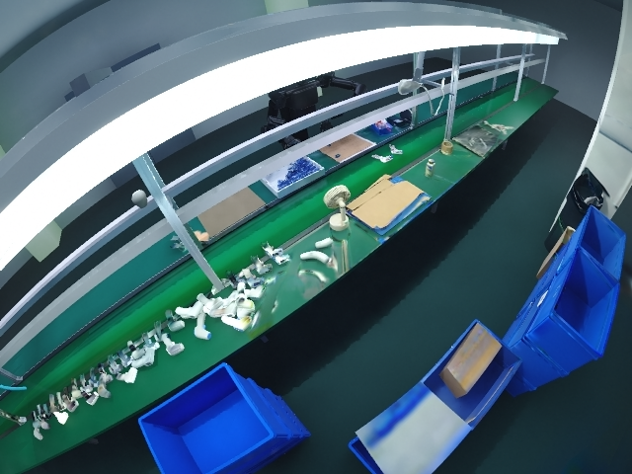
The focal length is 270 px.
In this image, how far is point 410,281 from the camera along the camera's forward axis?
2145mm

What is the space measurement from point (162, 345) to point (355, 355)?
1.285 meters

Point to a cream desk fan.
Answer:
[331, 200]

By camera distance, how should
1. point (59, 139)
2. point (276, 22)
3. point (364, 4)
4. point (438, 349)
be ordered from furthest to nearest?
point (438, 349) → point (364, 4) → point (276, 22) → point (59, 139)

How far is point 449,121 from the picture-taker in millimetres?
1843

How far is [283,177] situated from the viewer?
1.885 m

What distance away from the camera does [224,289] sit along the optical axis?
54.08 inches

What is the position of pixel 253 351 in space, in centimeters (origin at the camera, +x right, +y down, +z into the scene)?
(-48.4, 88.0, 193.7)

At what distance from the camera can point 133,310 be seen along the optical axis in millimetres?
1344

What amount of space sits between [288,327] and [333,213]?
993 mm

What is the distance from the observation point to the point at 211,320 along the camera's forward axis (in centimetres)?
125.9

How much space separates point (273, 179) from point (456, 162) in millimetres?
1385

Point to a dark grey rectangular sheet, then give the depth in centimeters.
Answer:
(480, 134), 205.2 centimeters

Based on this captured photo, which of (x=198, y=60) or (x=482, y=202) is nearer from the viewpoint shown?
(x=198, y=60)

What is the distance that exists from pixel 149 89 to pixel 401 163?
175.6 centimetres

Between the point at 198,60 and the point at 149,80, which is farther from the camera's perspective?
the point at 198,60

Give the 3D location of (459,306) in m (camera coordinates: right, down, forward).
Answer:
(1.147, 0.556, 1.917)

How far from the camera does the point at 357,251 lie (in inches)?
55.97

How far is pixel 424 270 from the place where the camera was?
2196 millimetres
